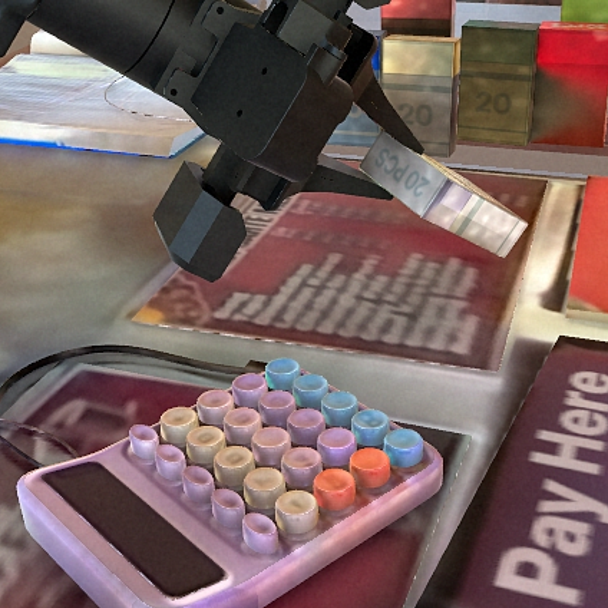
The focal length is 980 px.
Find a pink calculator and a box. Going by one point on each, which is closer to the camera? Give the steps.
Pink calculator: at (195, 561), depth: about 35.6 cm
Box: at (438, 188), depth: about 48.5 cm
Depths: 35.6 < 48.5
Answer: pink calculator
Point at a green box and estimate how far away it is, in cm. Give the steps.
Pixel: (488, 112)
Opposite edges: (491, 143), (501, 21)
Span in the image = sqrt((501 - 491)^2 + (143 - 21)^2) = 122 px
True span: about 8.7 cm
Distance = focal length * true span / span in the image = 980 * 8.7 / 122 = 69.9 cm
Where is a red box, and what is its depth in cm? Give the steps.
Pixel: (572, 55)
Opposite edges: (569, 146), (578, 21)
Span in the image = sqrt((578 - 569)^2 + (146 - 21)^2) = 125 px
True span: about 8.9 cm
Distance = focal length * true span / span in the image = 980 * 8.9 / 125 = 69.8 cm
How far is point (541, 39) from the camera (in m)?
0.70
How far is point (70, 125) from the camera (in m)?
0.81
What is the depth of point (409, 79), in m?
0.73
